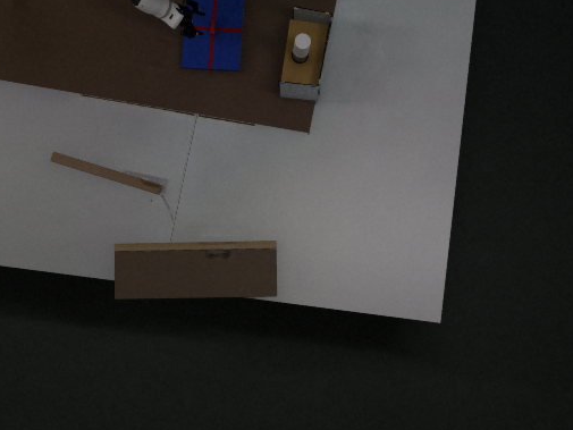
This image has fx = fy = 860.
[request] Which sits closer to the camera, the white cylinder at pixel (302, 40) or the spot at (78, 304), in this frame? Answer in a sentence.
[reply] The white cylinder at pixel (302, 40) is closer.
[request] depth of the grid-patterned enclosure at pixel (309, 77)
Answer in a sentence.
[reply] That's 3.32m.
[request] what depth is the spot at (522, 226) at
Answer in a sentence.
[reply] It's roughly 4.09m from the lens.
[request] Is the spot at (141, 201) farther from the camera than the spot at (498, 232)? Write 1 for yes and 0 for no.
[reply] 0
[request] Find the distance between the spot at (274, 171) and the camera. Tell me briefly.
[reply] Looks like 3.42m.
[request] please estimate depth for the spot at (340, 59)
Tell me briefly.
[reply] Maybe 3.47m.
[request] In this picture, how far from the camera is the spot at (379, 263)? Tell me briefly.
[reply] Looks like 3.38m.
